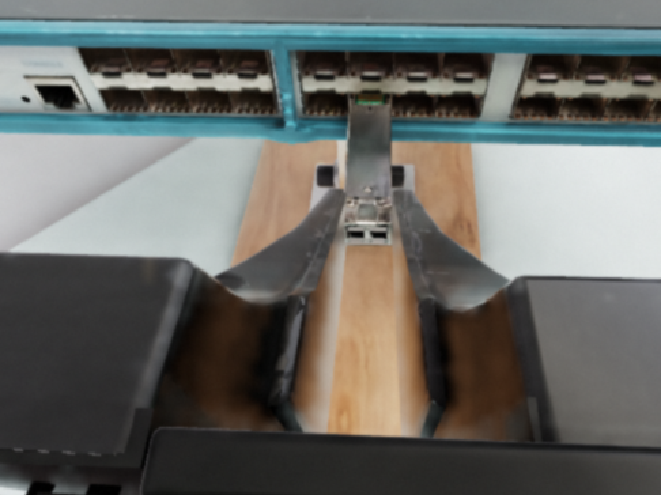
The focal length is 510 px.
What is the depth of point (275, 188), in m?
0.51
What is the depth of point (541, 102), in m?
0.17
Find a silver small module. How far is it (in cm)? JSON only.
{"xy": [367, 110], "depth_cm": 15.9}
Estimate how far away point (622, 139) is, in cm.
17.0
